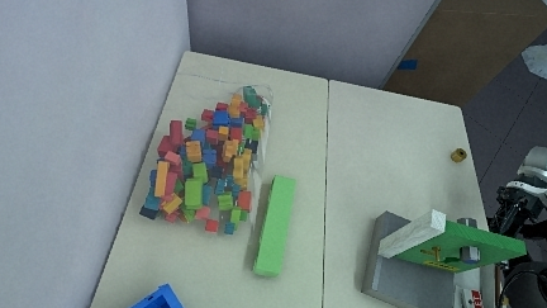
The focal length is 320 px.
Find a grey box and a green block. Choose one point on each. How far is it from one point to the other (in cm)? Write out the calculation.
Grey box: pixel (405, 273), depth ≈ 59.5 cm
Green block: pixel (266, 263), depth ≈ 56.0 cm
Difference across the image ≈ 25.5 cm
Depth difference = 59.5 - 56.0 = 3.5 cm
Straight-line distance = √(difference across the image² + depth difference²) = √(25.5² + 3.5²) = 25.7 cm
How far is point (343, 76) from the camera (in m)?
0.950
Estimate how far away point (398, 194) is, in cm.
73.4
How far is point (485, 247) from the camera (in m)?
0.483
